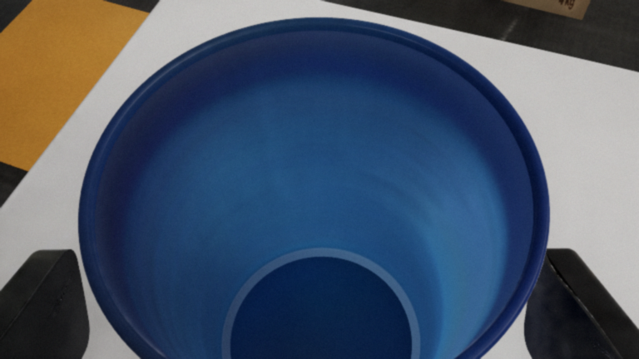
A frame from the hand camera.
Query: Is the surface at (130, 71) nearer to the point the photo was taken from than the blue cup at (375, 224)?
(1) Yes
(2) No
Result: (2)
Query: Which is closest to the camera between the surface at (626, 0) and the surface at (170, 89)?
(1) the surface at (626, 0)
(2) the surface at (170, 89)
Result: (2)
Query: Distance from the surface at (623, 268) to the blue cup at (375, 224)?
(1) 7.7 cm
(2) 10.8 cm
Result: (1)
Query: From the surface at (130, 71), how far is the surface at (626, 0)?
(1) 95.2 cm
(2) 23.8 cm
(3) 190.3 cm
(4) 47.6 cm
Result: (3)
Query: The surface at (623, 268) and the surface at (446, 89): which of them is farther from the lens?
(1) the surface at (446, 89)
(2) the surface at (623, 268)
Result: (2)
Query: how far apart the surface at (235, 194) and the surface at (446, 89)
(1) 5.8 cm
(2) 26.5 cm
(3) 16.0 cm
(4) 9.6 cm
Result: (1)
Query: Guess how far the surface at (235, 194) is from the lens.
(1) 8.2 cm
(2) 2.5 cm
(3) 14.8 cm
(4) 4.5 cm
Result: (3)
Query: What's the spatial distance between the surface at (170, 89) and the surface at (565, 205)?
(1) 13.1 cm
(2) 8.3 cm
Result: (1)
